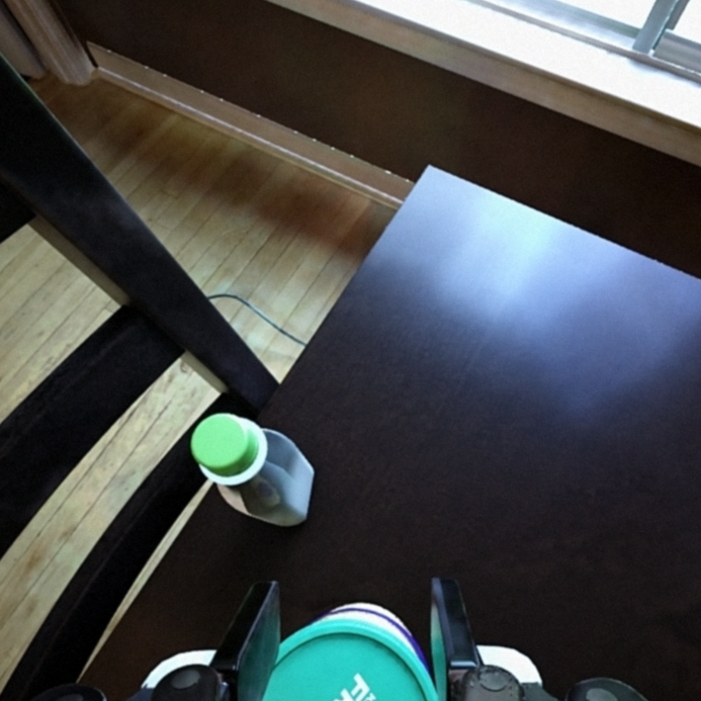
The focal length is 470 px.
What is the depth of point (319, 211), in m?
1.384
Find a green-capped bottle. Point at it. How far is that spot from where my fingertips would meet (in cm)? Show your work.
Where the fingertips would meet: pixel (356, 609), depth: about 13.6 cm
Green-capped bottle: pixel (224, 444), depth: about 20.3 cm
Ahead = object depth - fingertip depth = 20.3 - 13.6 = 6.7 cm
Right of the fingertips: about -6.2 cm
Down from the fingertips: about -3.8 cm
Distance = sqrt(ahead^2 + right^2 + down^2) = sqrt(6.7^2 + (-6.2)^2 + (-3.8)^2) = 9.9 cm
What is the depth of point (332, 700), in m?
0.201
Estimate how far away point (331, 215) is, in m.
1.379
